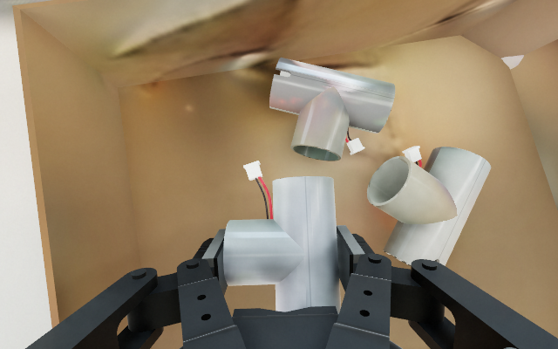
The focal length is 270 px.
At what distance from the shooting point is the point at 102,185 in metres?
0.155

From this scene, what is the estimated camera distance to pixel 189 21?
0.465 feet

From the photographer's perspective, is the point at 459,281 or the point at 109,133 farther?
the point at 109,133

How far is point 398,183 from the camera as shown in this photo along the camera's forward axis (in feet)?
0.564

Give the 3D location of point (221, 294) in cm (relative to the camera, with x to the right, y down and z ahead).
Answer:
(-1.7, 3.5, 7.8)

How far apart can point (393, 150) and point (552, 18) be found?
0.117 m

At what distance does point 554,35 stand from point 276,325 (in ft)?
0.776

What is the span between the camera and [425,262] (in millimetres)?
99

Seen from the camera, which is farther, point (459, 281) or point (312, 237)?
point (312, 237)

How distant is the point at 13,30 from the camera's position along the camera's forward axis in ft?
0.680

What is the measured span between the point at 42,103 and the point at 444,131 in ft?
0.770

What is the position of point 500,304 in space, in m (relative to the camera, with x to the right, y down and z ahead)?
(0.064, 0.037, 0.077)

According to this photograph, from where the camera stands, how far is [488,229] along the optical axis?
0.179 meters

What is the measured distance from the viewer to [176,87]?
0.640 feet

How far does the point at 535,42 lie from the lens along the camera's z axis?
0.577 feet

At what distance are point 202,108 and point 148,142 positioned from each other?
0.148 ft

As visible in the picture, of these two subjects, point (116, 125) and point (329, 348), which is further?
point (116, 125)

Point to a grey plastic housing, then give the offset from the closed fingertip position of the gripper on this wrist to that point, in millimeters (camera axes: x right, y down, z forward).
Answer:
[259,248], offset (-11, -5, -24)
